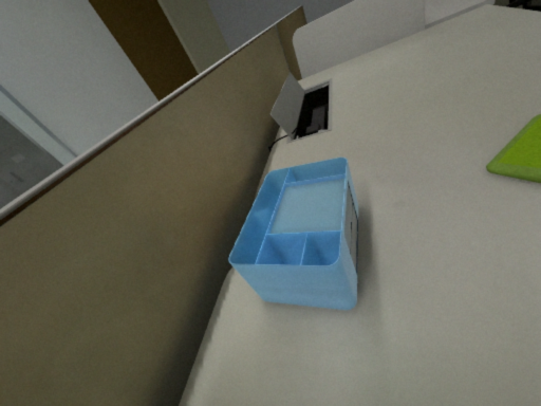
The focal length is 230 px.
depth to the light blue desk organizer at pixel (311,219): 29.5 cm.
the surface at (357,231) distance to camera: 36.3 cm.
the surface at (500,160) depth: 33.9 cm.
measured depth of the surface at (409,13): 95.8 cm.
